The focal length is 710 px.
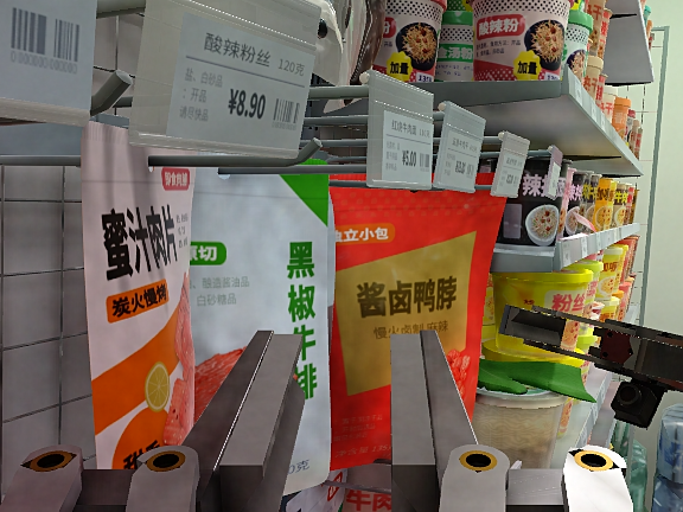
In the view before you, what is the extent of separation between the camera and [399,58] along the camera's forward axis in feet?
2.545

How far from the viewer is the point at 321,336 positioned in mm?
493

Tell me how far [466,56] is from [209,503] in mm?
836

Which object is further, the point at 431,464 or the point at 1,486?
the point at 1,486

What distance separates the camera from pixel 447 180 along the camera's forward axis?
357 millimetres

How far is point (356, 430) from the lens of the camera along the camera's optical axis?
0.683m

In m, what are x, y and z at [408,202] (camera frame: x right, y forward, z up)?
(0.066, 0.693, 0.053)

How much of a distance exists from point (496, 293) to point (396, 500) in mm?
802

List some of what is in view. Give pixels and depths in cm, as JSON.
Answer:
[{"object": "green curved sheet", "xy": [569, 384], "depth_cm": 77.5}]

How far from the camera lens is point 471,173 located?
38.9cm

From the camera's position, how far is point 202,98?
0.546ft

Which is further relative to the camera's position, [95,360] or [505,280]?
[505,280]

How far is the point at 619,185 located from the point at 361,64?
1107mm

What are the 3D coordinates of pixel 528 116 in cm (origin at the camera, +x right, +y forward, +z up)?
(23.0, 85.8, 17.2)

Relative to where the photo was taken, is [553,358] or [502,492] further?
[553,358]

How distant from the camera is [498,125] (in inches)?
38.18

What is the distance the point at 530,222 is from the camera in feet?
2.503

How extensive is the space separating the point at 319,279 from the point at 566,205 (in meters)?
0.557
